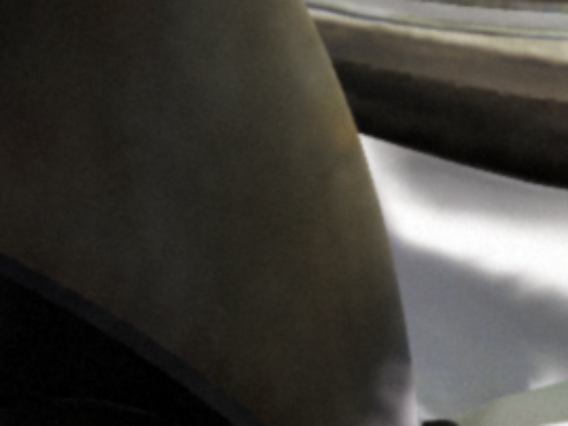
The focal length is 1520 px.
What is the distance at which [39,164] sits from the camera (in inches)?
3.59

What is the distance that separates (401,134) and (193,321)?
0.315 metres

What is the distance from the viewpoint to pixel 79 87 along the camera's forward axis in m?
0.096

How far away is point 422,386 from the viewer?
42.7 cm

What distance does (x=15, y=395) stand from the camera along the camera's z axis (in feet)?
0.625

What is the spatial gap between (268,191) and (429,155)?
0.894ft

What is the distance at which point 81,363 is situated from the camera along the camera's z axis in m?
0.189

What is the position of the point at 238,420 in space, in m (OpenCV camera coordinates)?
(-0.003, 0.013, 0.093)

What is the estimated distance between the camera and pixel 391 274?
4.80 inches

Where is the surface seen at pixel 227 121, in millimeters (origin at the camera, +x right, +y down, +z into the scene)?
(-4, -6, 104)

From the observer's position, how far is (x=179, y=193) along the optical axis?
97 mm

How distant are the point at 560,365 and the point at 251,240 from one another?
320mm

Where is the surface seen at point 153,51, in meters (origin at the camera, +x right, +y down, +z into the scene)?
(-0.009, -0.011, 0.102)

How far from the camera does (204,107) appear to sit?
103 millimetres

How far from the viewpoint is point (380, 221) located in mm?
124
